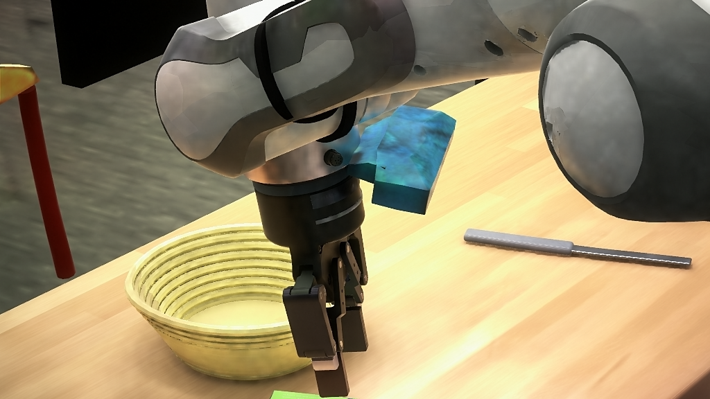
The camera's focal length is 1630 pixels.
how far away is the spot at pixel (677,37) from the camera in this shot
Roughly 0.65 m
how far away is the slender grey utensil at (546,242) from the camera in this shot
Roughly 1.63 m
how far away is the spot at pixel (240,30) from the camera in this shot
Roughly 0.97 m
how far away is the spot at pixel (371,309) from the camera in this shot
Roughly 1.52 m
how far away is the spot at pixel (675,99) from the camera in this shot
Roughly 0.64 m
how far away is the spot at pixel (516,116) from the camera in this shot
Roughly 1.96 m
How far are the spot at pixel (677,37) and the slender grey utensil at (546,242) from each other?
Roughly 0.99 m
